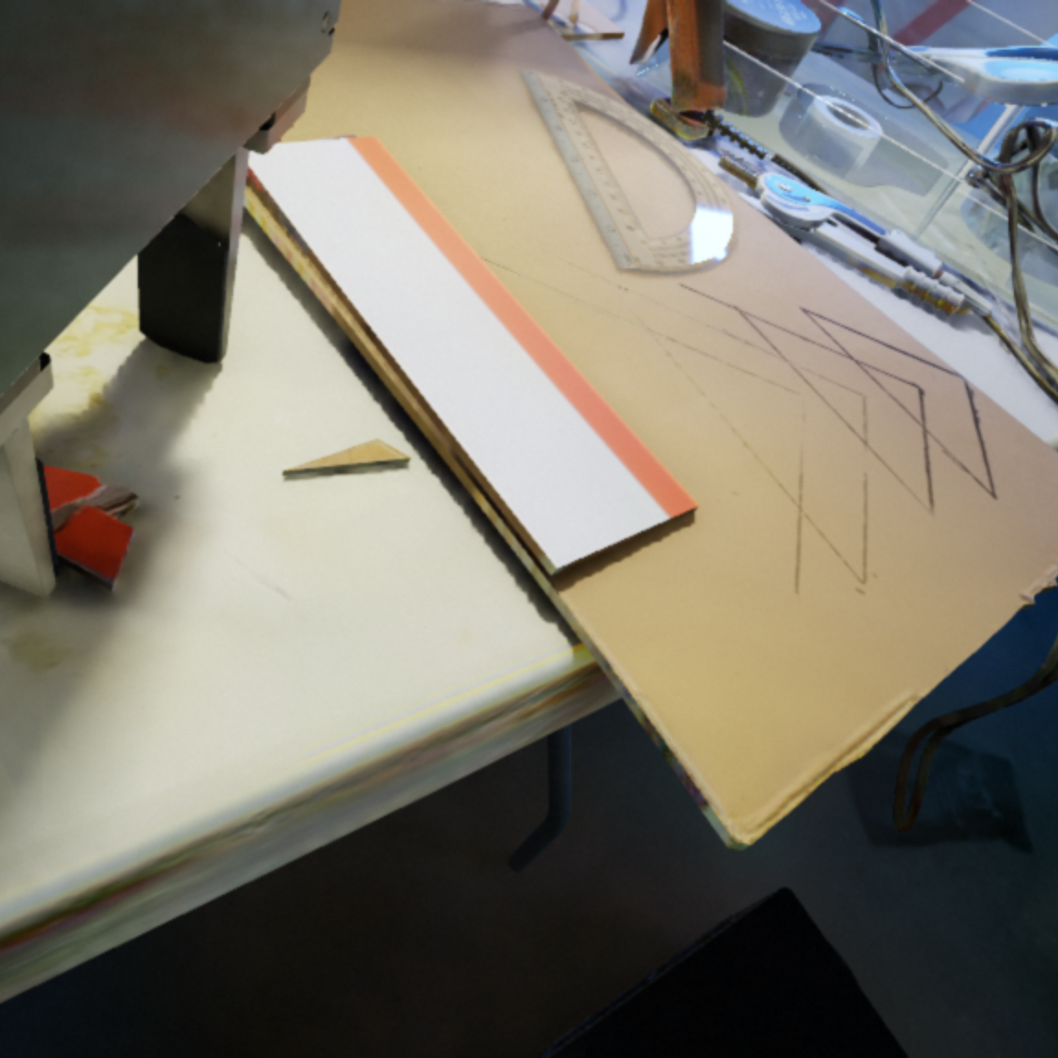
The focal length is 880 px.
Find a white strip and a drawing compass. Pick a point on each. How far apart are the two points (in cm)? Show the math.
White strip: pixel (548, 483), depth ≈ 25.4 cm
Drawing compass: pixel (915, 276), depth ≈ 41.4 cm
Gap across the image ≈ 21.3 cm
Depth gap = 41.4 − 25.4 = 16.0 cm
Straight-line distance = √(gap across the image² + depth gap²) = √(21.3² + 16.0²) = 26.6 cm
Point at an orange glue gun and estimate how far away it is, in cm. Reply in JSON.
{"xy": [686, 101], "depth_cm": 44.9}
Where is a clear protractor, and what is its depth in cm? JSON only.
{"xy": [608, 219], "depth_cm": 36.0}
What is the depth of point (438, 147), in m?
0.36
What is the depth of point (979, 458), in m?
0.33
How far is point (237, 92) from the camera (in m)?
0.17
